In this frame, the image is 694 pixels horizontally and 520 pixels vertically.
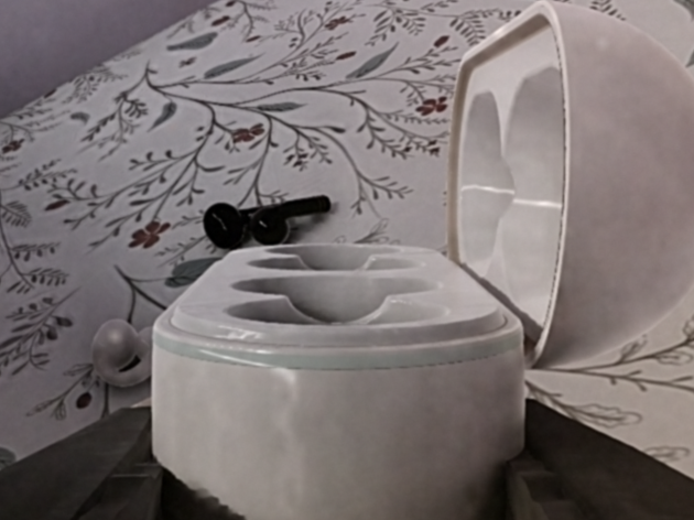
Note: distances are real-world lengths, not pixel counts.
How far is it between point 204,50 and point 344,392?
60.1cm

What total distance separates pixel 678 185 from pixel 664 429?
0.784ft

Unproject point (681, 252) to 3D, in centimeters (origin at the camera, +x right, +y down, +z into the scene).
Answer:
(2.0, 0.0, 7.2)

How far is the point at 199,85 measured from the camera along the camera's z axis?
1.995 ft

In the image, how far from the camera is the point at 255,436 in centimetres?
6.7

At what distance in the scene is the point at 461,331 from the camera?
2.79 inches

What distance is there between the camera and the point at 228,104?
57.3 centimetres

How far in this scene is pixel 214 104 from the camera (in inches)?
22.83

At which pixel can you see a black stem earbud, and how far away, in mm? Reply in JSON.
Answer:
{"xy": [271, 234], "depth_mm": 434}

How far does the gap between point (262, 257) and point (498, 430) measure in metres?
0.05

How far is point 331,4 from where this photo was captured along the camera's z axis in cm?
63.7

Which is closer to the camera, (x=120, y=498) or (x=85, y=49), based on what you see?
(x=120, y=498)

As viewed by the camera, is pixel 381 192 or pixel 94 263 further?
pixel 94 263

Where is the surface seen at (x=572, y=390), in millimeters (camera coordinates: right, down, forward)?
(59, 34, 321)

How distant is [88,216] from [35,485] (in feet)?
1.54

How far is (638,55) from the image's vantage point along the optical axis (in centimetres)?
7.2

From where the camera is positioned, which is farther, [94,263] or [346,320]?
[94,263]

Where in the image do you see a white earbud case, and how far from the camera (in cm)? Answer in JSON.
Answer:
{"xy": [578, 212], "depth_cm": 6.6}

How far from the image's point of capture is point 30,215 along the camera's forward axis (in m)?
0.55
